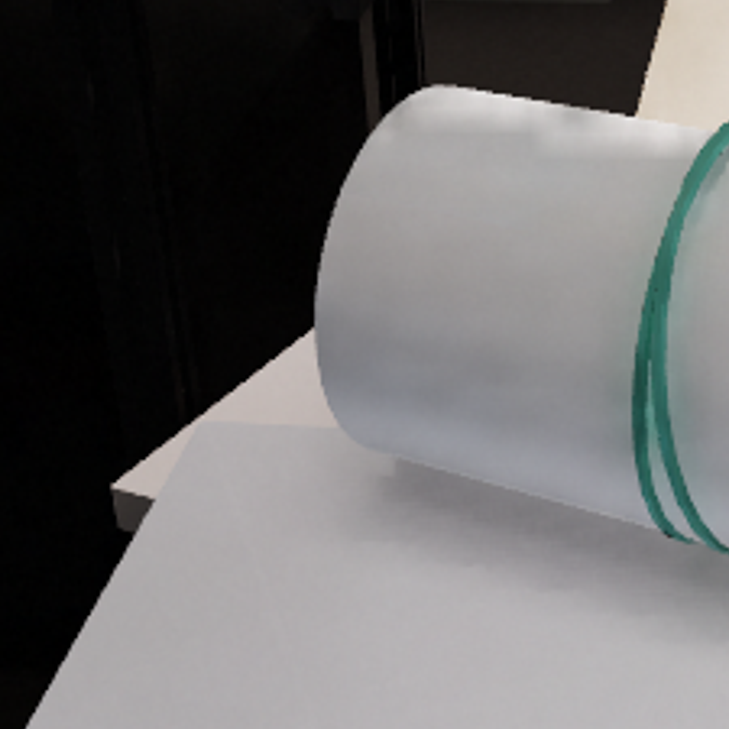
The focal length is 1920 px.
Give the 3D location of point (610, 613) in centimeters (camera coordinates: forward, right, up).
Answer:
(30.4, 3.9, -4.0)

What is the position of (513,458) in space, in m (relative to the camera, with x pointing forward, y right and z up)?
(0.307, 0.024, -0.015)

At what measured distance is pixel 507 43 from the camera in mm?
2576

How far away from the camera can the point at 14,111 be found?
1.103 m

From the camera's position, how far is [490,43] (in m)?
2.580

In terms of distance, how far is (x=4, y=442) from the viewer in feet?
3.447

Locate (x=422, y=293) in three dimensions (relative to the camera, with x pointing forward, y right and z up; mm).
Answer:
(302, 9, 11)

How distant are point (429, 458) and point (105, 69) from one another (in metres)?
0.540

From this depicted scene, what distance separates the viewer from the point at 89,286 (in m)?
0.986

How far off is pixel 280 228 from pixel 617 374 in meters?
0.861

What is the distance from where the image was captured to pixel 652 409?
11.18 inches

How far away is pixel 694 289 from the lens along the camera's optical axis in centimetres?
28.0

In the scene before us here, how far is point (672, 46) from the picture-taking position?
52.7 cm

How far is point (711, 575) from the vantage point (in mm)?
310
